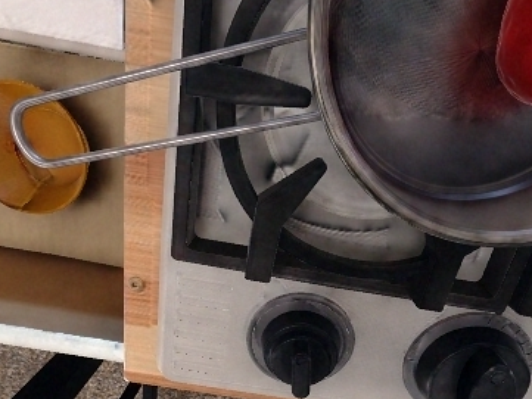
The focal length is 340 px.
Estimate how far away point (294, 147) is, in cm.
12.0
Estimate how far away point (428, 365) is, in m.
0.147
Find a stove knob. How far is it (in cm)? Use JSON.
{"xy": [295, 354], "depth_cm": 13.0}
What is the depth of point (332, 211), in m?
0.131
